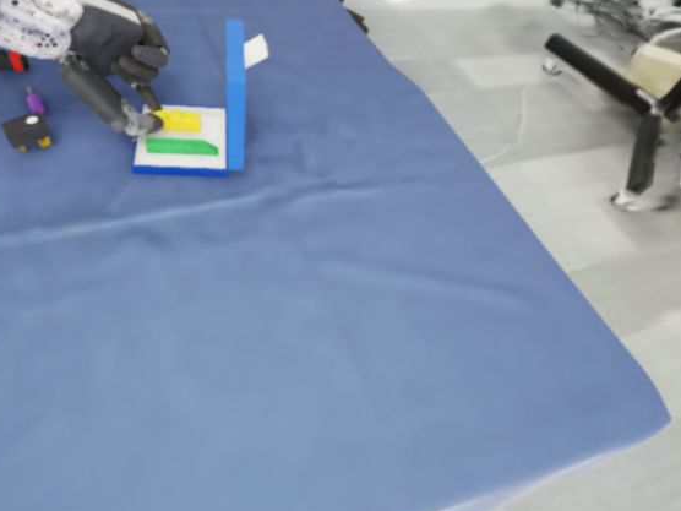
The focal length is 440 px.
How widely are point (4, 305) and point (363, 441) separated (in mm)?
312

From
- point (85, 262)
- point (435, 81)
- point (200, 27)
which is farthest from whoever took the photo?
point (435, 81)

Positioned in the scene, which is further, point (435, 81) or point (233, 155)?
point (435, 81)

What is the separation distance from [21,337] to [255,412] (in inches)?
7.73

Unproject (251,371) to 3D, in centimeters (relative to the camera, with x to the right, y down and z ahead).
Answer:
(-7.6, 9.6, 34.5)

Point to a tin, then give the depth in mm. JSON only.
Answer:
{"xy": [221, 123], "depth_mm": 527}

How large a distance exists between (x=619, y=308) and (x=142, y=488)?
1.593 meters

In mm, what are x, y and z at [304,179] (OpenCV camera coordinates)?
(-47, -83, 503)

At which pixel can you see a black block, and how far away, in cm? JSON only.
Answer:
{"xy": [15, 129], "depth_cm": 41.0}

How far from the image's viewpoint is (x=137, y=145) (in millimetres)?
468

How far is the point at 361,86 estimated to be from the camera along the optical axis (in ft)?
2.128

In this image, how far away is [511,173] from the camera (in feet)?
6.090

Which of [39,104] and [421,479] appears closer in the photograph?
[421,479]

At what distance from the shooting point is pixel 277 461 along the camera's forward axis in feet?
1.009

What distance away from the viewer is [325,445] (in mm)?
324

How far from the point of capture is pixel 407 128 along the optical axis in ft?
1.996

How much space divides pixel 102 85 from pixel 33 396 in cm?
29.2

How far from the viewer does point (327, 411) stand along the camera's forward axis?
0.341m

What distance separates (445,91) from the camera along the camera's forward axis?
214.4cm
